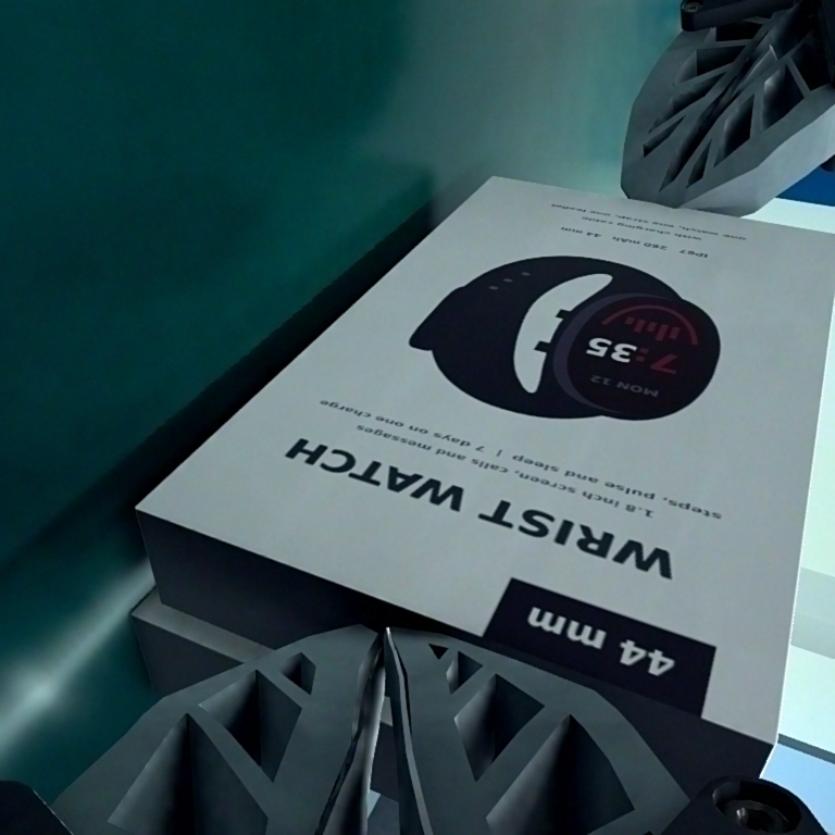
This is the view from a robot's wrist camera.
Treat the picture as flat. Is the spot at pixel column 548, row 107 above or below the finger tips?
above

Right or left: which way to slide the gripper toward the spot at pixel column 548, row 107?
right

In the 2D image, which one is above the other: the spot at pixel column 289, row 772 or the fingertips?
the fingertips

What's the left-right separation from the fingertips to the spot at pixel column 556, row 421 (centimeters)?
right by 3.1 cm

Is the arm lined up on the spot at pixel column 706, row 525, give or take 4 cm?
no

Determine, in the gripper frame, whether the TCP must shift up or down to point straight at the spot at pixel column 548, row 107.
up

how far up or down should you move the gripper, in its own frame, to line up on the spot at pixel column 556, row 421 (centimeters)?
up by 2.7 cm

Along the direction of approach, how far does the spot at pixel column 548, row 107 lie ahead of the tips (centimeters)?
approx. 22.2 cm

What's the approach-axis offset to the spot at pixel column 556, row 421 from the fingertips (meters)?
approx. 0.036 m

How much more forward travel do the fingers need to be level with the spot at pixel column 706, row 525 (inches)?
approx. 0.4 in

